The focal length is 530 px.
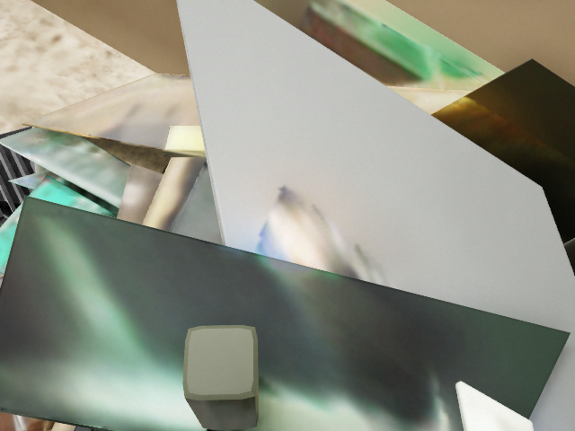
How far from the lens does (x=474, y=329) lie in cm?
14.9

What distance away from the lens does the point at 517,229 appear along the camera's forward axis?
0.576ft

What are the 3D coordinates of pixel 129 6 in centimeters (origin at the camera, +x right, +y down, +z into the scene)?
(-10.5, -13.9, 35.5)

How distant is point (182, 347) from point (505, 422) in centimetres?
8.5

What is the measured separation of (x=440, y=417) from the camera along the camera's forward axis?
0.451 ft

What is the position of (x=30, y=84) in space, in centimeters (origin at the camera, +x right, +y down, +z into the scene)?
(-17.1, -8.7, 35.4)

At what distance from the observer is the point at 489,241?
0.172 meters

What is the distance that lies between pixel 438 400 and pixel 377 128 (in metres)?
0.093

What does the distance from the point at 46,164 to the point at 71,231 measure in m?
0.116

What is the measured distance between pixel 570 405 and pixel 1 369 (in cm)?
15.2

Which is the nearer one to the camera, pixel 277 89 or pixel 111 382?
pixel 111 382

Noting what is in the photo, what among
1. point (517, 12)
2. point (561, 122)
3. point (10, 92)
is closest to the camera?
point (561, 122)

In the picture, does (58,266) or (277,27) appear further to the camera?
(277,27)

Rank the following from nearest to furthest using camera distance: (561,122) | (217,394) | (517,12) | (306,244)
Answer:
(217,394)
(306,244)
(561,122)
(517,12)

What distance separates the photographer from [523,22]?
26.2 centimetres

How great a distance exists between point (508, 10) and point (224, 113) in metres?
0.166

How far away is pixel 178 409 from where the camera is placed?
13.2 cm

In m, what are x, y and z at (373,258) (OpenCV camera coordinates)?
(0.026, 0.013, 0.162)

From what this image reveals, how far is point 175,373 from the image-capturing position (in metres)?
0.136

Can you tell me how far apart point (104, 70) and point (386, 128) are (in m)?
0.263

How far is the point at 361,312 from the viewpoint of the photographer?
0.485 ft

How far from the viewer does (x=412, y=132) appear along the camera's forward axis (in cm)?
18.9

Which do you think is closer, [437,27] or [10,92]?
[437,27]
